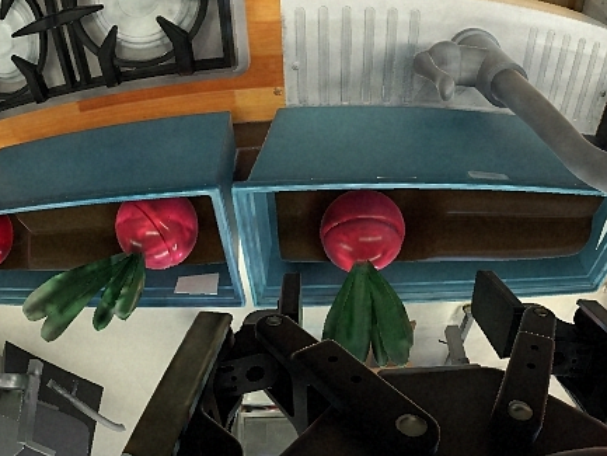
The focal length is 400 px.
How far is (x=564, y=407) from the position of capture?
7.5 centimetres

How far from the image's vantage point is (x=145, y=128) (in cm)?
28.0

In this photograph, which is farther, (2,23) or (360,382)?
(2,23)

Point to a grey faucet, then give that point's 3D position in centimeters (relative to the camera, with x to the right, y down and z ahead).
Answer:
(567, 145), at (13.3, -4.5, 16.9)

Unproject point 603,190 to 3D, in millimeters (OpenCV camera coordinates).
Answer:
(143, -22, 153)

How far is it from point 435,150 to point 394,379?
170 mm

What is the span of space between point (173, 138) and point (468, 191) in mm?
196

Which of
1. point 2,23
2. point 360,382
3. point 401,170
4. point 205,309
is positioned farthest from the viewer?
point 205,309

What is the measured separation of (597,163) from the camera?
0.496 ft

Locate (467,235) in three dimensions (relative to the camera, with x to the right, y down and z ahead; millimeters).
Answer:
(106, 3, 242)

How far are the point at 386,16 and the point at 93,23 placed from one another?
0.775 feet

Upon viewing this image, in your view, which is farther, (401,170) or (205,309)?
(205,309)

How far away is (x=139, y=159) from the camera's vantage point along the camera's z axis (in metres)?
0.240

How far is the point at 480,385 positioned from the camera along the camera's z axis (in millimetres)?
87

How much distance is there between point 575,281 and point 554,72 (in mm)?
195

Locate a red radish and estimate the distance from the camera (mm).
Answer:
[360,216], 226 mm

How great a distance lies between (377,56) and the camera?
0.309m

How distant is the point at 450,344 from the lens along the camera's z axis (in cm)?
142.1

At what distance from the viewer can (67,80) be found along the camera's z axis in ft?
0.944
